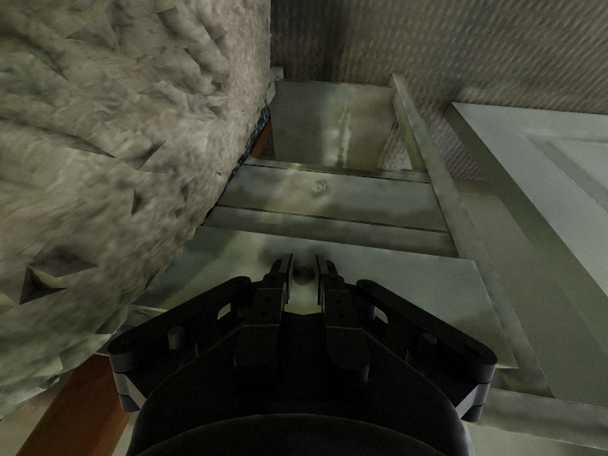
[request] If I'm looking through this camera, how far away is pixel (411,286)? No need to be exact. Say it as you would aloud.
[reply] Sixteen centimetres.
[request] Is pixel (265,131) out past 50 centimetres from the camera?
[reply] Yep.
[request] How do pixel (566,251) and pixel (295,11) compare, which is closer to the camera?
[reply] Pixel (566,251).
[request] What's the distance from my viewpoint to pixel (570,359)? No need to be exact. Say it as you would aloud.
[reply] Forty-one centimetres.
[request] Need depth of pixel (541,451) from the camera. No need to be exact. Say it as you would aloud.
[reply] Thirty-three centimetres.
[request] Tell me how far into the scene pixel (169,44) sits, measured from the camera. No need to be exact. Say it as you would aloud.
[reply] Nine centimetres.
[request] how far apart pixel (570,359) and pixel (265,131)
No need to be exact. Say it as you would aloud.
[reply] Ninety-three centimetres.
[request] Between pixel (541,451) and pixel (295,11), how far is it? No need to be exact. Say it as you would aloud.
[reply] Ninety-nine centimetres.
